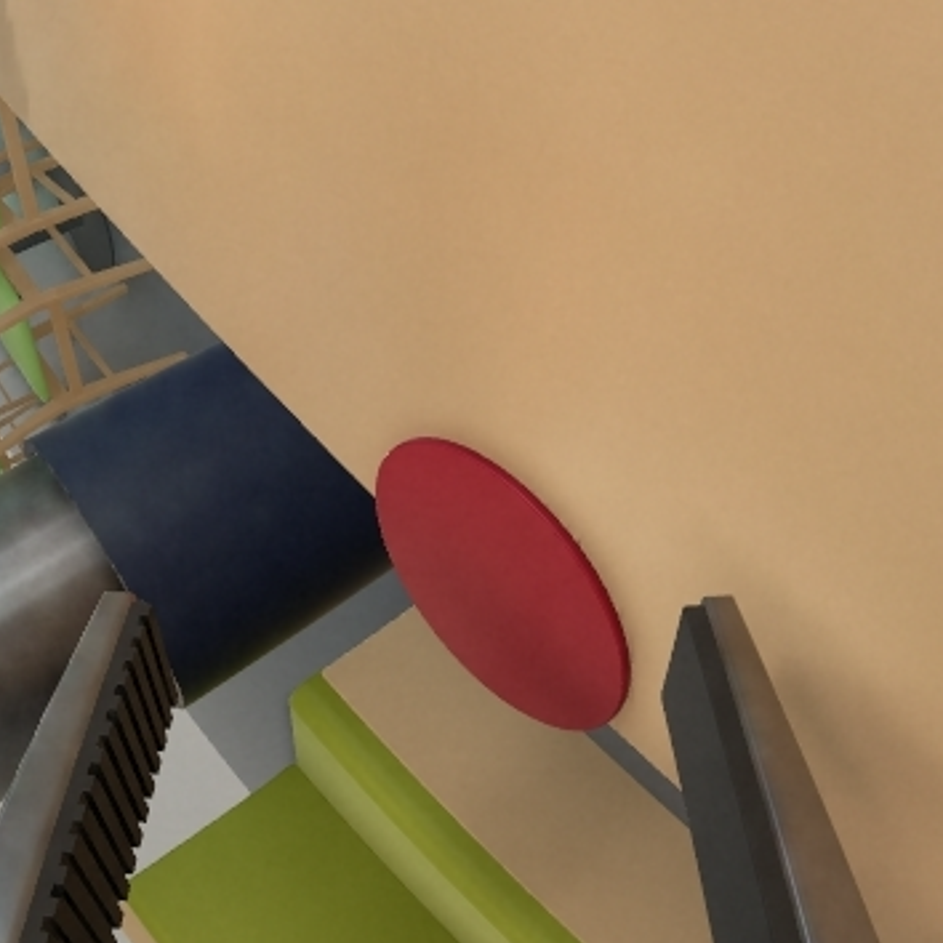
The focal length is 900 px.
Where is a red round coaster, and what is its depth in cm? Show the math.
Pixel: (520, 571)
Endpoints: (398, 445), (607, 722)
Size in pixels = √((607 − 398)² + (722 − 445)²) = 347 px
Physical size ≈ 8.9 cm
Distance from the camera = focal length × physical size ÷ size in pixels = 900 × 8.9 ÷ 347 = 23.1 cm
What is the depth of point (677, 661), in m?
0.12
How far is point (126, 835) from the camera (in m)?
0.10
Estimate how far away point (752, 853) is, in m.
0.08
